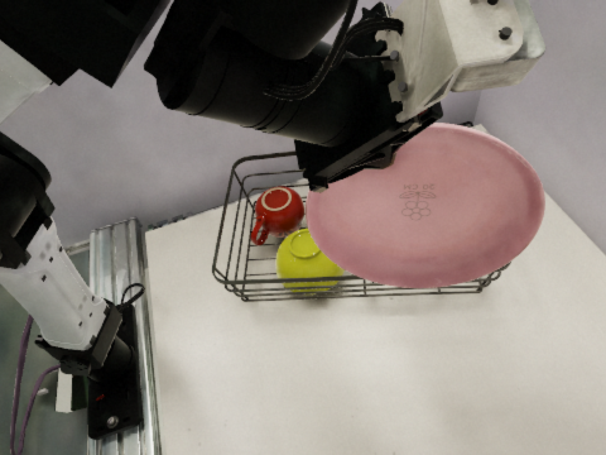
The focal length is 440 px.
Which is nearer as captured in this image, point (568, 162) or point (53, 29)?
point (53, 29)

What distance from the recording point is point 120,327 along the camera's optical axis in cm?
68.8

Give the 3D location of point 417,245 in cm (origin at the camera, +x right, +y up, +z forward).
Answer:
(11.6, -1.9, 44.3)

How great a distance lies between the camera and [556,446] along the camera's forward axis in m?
0.53

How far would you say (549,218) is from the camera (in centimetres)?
73.2

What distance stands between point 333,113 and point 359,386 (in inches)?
18.22

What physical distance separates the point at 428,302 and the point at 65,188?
2.113ft

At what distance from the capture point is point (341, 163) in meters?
0.28

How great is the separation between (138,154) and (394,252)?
0.51 meters

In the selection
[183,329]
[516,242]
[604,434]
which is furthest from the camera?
[183,329]

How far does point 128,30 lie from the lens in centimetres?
17.1

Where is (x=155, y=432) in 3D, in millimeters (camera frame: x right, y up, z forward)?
(-208, -291, 618)

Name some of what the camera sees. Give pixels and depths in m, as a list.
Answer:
- red mug (278, 202): 0.718 m

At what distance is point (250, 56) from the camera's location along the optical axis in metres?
0.20

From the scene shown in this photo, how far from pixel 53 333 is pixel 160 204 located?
0.40m

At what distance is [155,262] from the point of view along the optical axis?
0.79 meters

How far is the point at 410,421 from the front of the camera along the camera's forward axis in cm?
56.6

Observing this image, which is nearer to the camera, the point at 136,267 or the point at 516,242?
the point at 516,242
